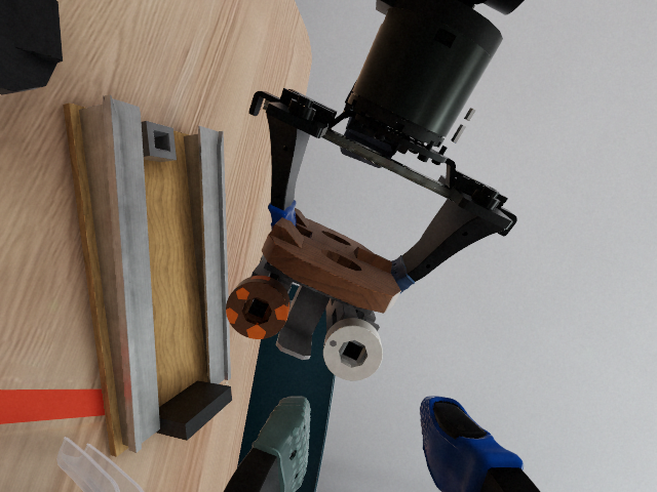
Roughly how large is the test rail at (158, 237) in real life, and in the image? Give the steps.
Physical size ≈ 26.5 cm
Edge pixels: (143, 120), (186, 440)
Size in pixels = √((186 − 143)² + (440 − 120)²) = 323 px
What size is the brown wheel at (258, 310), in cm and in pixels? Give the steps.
Physical size ≈ 3.4 cm
Edge pixels: (258, 275), (258, 339)
Size in pixels = 339 − 275 = 64 px
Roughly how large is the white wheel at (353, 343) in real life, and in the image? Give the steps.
Physical size ≈ 3.4 cm
Edge pixels: (353, 317), (353, 381)
Size in pixels = 381 − 317 = 64 px
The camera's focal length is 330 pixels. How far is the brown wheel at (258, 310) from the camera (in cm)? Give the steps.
Distance from the camera = focal length × physical size ÷ size in pixels = 330 × 3.4 ÷ 64 = 17.5 cm
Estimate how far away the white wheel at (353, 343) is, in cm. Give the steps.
Distance from the camera = focal length × physical size ÷ size in pixels = 330 × 3.4 ÷ 64 = 17.5 cm
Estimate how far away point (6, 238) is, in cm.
20.1
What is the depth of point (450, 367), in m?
1.248
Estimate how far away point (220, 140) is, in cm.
32.2
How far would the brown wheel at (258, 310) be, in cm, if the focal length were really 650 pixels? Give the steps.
Distance from the camera = focal length × physical size ÷ size in pixels = 650 × 3.4 ÷ 64 = 34.5 cm
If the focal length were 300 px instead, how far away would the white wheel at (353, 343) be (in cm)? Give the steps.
Distance from the camera = focal length × physical size ÷ size in pixels = 300 × 3.4 ÷ 64 = 15.9 cm
